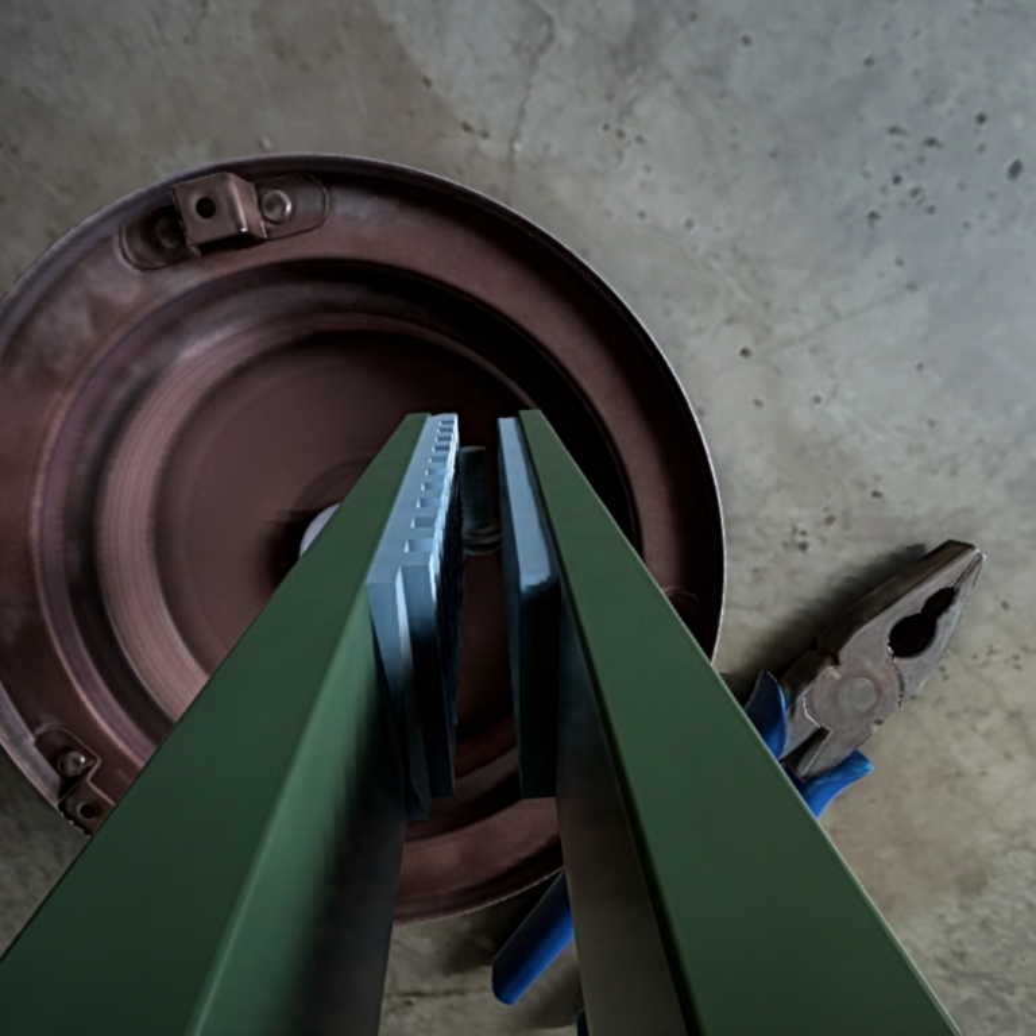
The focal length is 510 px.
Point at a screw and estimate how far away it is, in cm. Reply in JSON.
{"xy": [476, 482], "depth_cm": 7.4}
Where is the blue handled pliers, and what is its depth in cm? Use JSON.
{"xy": [873, 641], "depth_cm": 15.3}
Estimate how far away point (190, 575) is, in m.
0.16
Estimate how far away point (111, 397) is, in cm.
13.0
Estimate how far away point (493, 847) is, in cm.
14.1
